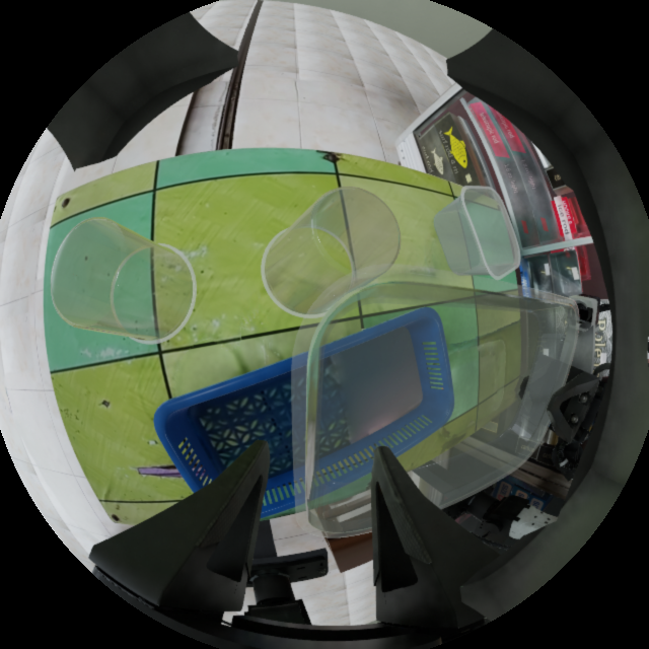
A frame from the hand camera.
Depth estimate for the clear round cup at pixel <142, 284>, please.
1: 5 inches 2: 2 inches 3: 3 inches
1
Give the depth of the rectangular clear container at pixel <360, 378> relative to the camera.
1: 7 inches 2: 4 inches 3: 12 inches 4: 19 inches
2
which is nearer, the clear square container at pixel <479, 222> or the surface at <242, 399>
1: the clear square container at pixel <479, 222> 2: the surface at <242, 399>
2
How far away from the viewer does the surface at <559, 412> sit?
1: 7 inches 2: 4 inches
2
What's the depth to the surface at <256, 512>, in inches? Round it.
3 inches
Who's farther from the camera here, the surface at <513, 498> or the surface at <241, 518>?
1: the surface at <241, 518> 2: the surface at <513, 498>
2
